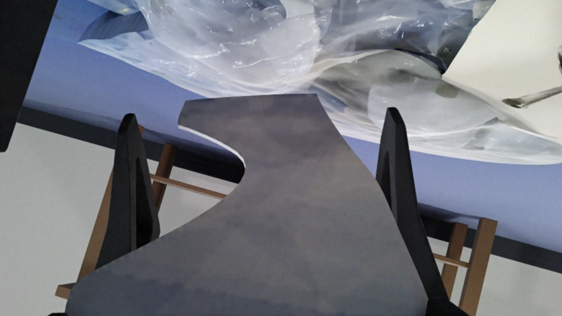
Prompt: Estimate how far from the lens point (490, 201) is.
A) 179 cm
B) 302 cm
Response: A

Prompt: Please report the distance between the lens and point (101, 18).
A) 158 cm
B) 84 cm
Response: B

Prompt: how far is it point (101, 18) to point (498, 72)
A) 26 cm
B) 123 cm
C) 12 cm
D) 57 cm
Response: D

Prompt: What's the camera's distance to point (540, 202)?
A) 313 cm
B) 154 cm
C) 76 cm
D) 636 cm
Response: B

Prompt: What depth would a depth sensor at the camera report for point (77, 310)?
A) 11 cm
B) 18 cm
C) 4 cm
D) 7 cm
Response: A

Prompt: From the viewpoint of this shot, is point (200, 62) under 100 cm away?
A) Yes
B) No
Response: A

